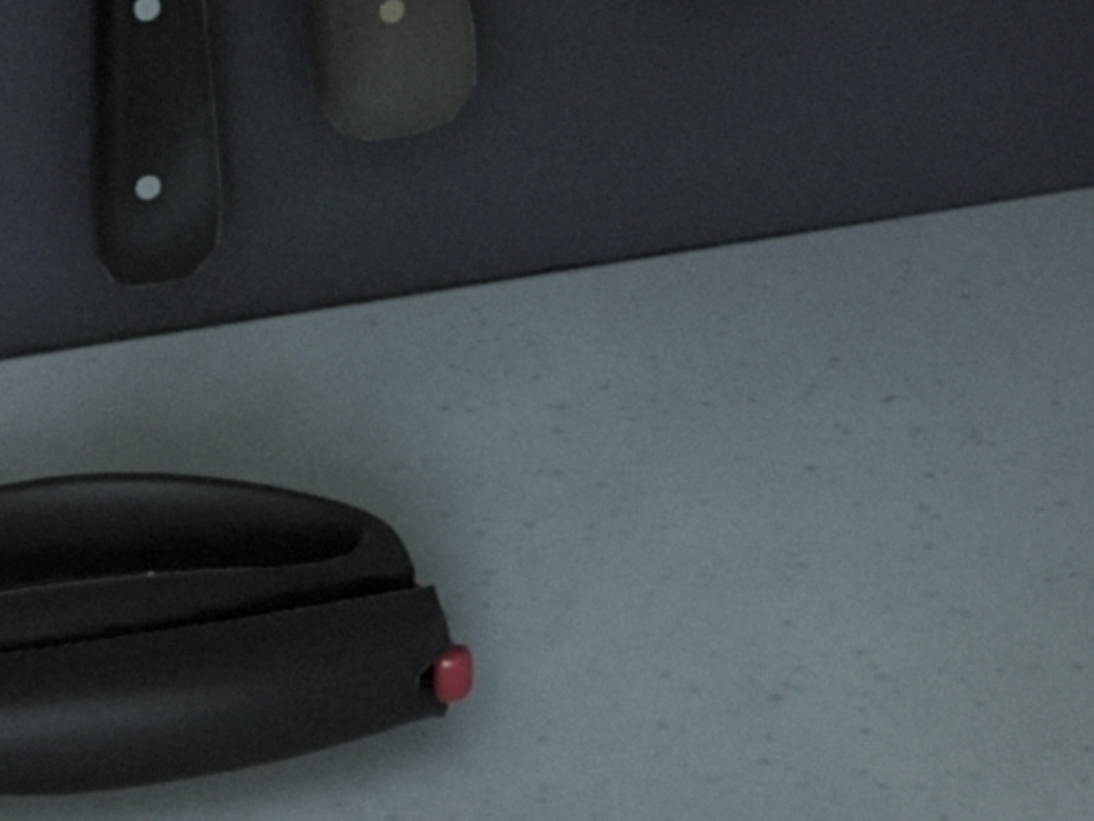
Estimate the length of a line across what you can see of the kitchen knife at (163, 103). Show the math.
True size ≈ 2.3 cm
Endpoints: (89, 103), (214, 103)
Size in pixels = 214 − 89 = 125 px
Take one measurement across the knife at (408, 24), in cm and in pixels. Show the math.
True size ≈ 3.1 cm
Endpoints: (304, 31), (471, 21)
Size in pixels = √((471 − 304)² + (31 − 21)²) = 167 px
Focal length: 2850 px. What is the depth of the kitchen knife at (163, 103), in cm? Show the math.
Distance from the camera = focal length × true size ÷ size in pixels = 2850 × 2.3 ÷ 125 = 52.4 cm
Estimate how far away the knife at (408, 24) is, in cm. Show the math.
Distance from the camera = focal length × true size ÷ size in pixels = 2850 × 3.1 ÷ 167 = 52.9 cm
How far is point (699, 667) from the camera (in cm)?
47.4
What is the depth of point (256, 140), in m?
0.55
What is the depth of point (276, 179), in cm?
56.0
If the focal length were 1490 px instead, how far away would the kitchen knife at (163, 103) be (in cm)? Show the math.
Distance from the camera = focal length × true size ÷ size in pixels = 1490 × 2.3 ÷ 125 = 27.4 cm
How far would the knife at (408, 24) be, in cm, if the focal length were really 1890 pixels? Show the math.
Distance from the camera = focal length × true size ÷ size in pixels = 1890 × 3.1 ÷ 167 = 35.1 cm
